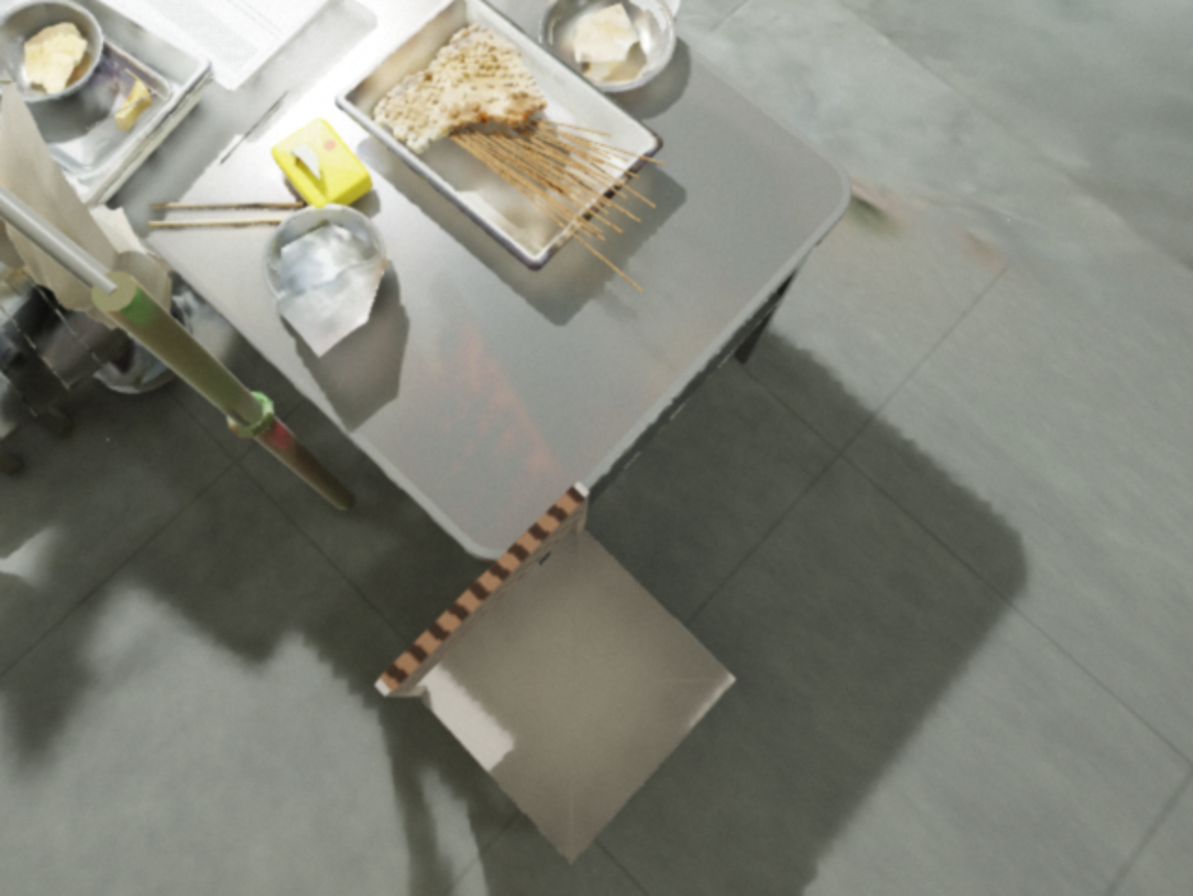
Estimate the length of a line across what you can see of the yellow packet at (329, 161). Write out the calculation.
Actual size ~ 9.4 cm
Edges: (296, 187), (348, 147)
Size in pixels = sqrt((348 - 296)**2 + (187 - 147)**2) = 66 px
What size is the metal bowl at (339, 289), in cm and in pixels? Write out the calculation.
Actual size ~ 16.6 cm
Edges: (281, 304), (378, 230)
Size in pixels = sqrt((378 - 281)**2 + (304 - 230)**2) = 122 px
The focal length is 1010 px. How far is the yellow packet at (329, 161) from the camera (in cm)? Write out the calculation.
Distance = focal length * actual size / size in pixels = 1010 * 9.4 / 66 = 143.8 cm
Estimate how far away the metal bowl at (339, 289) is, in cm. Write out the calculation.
Distance = focal length * actual size / size in pixels = 1010 * 16.6 / 122 = 137.4 cm
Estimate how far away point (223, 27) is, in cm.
151.5
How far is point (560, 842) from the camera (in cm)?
143.1
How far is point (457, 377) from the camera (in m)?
1.365
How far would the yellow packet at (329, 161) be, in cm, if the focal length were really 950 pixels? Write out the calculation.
Distance = focal length * actual size / size in pixels = 950 * 9.4 / 66 = 135.3 cm
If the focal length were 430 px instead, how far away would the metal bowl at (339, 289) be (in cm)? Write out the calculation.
Distance = focal length * actual size / size in pixels = 430 * 16.6 / 122 = 58.5 cm
